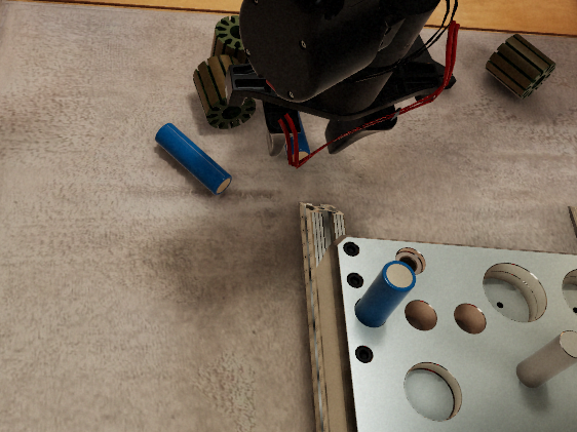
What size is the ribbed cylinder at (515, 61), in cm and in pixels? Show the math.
Physical size ≈ 5.3 cm
Opposite edges: (498, 47), (542, 84)
Size in the image = √((542 - 498)² + (84 - 47)²) = 57 px
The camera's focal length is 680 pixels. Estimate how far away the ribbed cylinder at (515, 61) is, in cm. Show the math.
Depth = focal length · physical size / size in the image = 680 · 5.3 / 57 = 63.2 cm
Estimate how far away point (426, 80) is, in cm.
46.4
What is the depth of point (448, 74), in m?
0.40
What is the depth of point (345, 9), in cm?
31.6
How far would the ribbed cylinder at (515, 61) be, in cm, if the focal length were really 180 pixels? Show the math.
Depth = focal length · physical size / size in the image = 180 · 5.3 / 57 = 16.7 cm
